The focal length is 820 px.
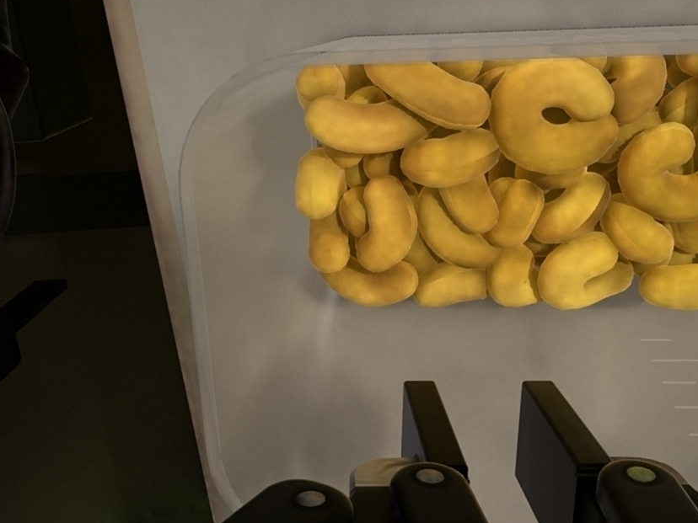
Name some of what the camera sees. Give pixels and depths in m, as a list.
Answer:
- puff (394, 200): 0.250 m

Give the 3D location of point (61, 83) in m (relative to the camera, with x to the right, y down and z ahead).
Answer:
(-0.307, -0.189, 0.879)

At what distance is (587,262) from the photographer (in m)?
0.252

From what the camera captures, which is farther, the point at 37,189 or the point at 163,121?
the point at 37,189

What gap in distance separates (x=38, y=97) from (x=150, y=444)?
0.600m

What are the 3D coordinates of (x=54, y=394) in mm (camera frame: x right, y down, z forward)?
(-440, 199, 1219)

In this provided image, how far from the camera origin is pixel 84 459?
1.253m

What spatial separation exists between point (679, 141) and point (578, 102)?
3.0 cm

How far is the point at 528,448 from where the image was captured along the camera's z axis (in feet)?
0.528

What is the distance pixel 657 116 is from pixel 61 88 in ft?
2.503

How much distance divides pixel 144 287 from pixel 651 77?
0.992 m

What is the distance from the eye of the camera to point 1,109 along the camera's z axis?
1.062 feet

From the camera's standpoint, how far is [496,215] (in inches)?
9.95

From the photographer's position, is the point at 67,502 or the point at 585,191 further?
the point at 67,502

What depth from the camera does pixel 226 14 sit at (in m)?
0.281

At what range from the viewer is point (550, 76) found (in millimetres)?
226

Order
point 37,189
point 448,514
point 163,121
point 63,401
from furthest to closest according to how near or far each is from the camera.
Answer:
1. point 63,401
2. point 37,189
3. point 163,121
4. point 448,514

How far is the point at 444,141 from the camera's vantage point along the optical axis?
23.4 cm
